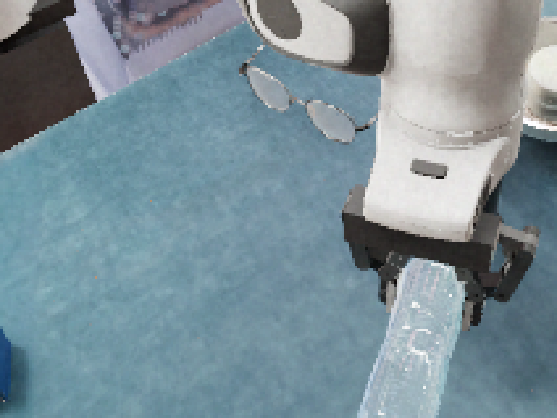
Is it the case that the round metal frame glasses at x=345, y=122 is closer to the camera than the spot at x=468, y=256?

No

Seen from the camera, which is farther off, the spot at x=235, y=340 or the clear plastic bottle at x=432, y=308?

The spot at x=235, y=340

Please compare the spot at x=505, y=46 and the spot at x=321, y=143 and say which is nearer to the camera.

The spot at x=505, y=46

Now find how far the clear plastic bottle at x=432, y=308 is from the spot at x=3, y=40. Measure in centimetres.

55.2 centimeters

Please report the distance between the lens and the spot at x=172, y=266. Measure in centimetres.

90.6 centimeters

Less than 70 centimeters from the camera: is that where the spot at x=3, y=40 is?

No

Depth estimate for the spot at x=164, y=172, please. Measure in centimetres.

96.0 centimeters

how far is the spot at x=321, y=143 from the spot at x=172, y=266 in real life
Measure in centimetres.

18.1 centimeters

